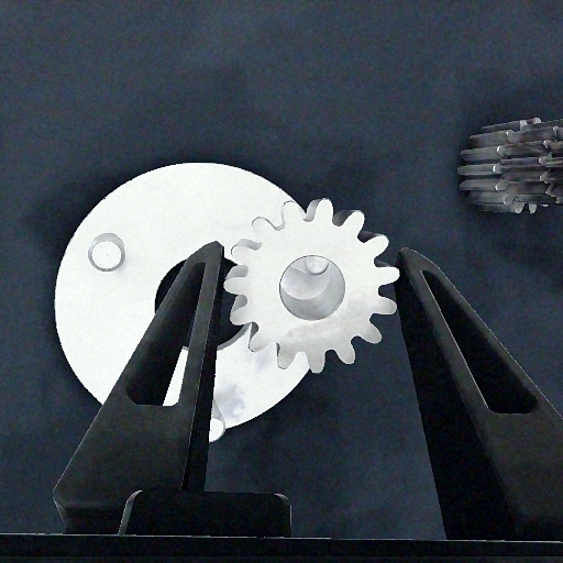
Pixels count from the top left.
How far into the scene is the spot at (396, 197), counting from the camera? Around 266 mm.
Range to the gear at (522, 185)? Around 243 mm.
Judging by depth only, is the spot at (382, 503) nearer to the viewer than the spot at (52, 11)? No.
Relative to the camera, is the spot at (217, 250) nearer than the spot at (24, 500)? Yes.
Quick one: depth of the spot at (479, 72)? Around 269 mm.
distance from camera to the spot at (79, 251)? Around 210 mm.
